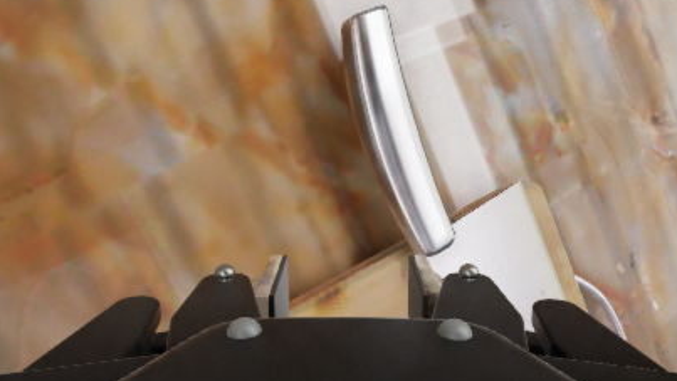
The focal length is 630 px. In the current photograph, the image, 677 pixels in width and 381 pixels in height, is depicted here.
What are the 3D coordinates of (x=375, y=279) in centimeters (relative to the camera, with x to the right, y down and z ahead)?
(1.7, 4.2, 29.4)

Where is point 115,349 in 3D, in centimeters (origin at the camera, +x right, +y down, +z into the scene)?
(-4.1, 2.9, 11.6)

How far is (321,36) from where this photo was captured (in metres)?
0.313

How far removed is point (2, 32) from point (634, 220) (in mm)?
366

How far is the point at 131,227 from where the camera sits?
0.263 m

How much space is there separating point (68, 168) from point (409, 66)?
0.176 m

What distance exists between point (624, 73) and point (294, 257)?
263mm

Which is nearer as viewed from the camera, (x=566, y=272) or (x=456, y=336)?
(x=456, y=336)

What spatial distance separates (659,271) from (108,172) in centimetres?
34.5

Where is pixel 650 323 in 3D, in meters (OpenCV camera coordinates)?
(0.200, 0.085, 0.402)

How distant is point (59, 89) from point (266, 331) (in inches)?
7.85

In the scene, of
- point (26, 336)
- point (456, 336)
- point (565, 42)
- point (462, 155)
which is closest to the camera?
point (456, 336)

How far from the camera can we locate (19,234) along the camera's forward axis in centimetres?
24.4

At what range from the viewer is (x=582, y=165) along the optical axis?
387mm

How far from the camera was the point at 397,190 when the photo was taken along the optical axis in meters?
0.289

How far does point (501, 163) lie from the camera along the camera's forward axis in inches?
14.08

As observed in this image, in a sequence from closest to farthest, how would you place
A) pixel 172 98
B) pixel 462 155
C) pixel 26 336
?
pixel 26 336, pixel 172 98, pixel 462 155

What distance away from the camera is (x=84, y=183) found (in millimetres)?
256

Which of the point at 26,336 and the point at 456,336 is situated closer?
the point at 456,336

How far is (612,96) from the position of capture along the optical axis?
0.406m

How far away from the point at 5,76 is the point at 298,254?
5.57 inches

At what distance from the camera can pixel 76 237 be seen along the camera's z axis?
0.253m

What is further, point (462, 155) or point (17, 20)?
point (462, 155)
